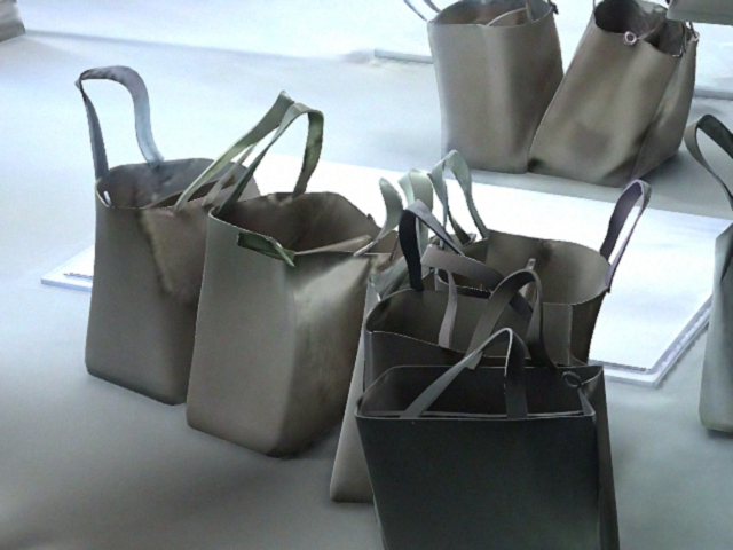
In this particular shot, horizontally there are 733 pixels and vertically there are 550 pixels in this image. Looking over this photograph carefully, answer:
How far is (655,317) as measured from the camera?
2.950m

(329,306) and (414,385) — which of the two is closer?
(414,385)

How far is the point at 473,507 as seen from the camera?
2.072 meters

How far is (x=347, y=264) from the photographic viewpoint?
8.339ft

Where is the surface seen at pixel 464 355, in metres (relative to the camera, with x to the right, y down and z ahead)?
(0.099, 0.082, 2.234)

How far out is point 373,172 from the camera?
11.580 feet

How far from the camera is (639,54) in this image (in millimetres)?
3464

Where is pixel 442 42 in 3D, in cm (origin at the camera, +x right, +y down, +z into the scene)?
(12.3, -37.3, 354.2)

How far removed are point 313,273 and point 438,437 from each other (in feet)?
1.665

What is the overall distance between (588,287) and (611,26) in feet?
3.922

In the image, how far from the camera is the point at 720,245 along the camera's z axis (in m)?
2.596

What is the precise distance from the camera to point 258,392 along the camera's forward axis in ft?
8.477

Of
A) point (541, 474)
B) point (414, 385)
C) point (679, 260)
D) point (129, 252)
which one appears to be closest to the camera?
point (541, 474)

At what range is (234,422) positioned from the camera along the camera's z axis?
2.611m

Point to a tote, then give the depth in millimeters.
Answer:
(291, 272), 2510 millimeters

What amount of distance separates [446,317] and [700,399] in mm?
511

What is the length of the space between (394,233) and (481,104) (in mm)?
904

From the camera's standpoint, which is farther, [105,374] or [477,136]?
[477,136]
